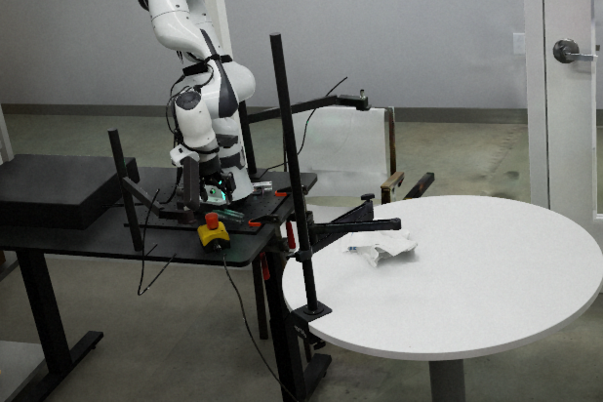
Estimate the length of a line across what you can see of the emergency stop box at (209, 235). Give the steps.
Real size ≈ 8.2 cm
Edges: (200, 240), (225, 227)
Apparent size = √((225 − 200)² + (240 − 227)²) = 28 px
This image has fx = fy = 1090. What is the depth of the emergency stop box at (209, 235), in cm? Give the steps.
Depth = focal length × real size ÷ apparent size = 1090 × 8.2 ÷ 28 = 319.2 cm
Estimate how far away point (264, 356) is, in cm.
405.1
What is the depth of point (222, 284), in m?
4.589
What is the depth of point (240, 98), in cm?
323.4
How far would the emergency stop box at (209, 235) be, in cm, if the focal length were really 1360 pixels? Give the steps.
Depth = focal length × real size ÷ apparent size = 1360 × 8.2 ÷ 28 = 398.3 cm
